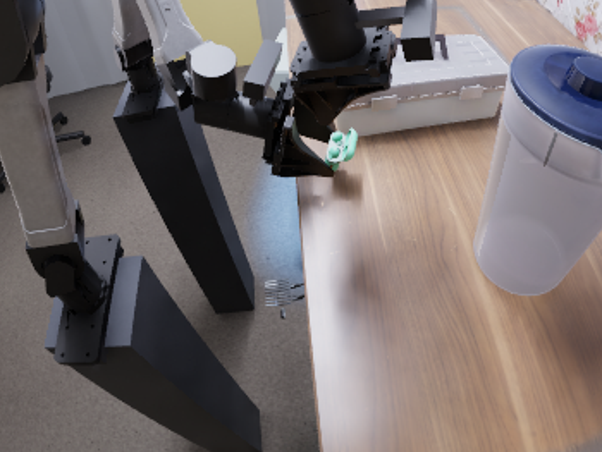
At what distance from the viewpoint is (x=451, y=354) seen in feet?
1.498

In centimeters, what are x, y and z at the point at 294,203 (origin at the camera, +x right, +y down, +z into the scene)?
(-2.5, -9.2, 178.5)

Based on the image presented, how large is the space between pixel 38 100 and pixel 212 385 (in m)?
0.677

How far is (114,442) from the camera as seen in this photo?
1.231 meters

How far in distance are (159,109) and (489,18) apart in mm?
832

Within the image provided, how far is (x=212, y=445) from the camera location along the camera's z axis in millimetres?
1059

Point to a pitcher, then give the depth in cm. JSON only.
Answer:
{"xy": [530, 217], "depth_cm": 37.6}

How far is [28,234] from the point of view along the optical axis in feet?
1.303

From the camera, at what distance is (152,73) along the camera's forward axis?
0.814 meters

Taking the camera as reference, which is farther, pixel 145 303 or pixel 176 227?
pixel 176 227

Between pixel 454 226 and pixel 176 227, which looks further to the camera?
pixel 176 227

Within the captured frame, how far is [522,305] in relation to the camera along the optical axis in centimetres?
48.0

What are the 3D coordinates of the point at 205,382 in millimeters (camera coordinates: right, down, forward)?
(-187, 303, 793)

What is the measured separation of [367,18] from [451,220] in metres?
0.318

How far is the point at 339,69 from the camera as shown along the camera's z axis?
0.383 m

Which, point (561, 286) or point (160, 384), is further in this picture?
point (160, 384)

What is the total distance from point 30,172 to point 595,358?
64.5 cm

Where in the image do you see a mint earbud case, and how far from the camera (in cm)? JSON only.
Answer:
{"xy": [334, 164], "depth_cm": 58.5}

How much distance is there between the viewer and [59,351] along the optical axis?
48.9 cm
